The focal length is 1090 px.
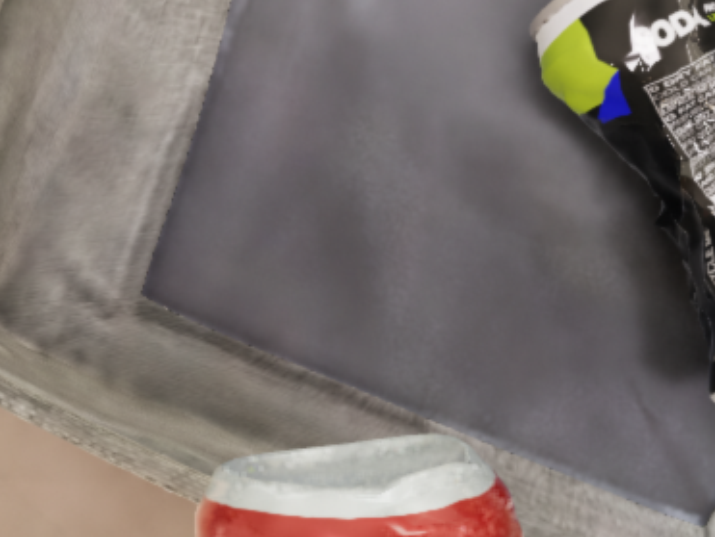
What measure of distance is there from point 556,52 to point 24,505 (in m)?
0.213

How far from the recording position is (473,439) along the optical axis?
0.339 metres

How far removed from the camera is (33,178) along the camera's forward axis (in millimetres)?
322

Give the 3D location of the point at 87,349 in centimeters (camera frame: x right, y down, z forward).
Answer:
(-8.4, 2.5, 33.7)

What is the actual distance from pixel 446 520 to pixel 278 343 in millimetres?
182

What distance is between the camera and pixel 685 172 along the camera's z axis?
0.944 feet

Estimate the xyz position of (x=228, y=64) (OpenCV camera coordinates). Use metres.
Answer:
(-0.040, -0.063, 0.342)

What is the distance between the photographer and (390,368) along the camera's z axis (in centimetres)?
34.2

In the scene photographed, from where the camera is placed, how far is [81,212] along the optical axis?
1.108 feet

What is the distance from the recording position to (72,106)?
12.83 inches

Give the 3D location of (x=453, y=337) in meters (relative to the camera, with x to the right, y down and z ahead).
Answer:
(0.030, 0.022, 0.342)

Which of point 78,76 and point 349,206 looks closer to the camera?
point 78,76

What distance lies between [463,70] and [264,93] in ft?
0.203

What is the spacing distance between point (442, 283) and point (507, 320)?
0.077ft

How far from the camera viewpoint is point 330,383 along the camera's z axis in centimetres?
33.9

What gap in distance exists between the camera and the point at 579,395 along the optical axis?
13.49 inches

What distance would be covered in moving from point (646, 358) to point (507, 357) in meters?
0.044

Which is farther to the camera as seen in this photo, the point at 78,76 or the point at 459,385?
the point at 459,385

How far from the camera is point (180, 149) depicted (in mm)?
338

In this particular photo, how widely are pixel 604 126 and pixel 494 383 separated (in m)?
0.087
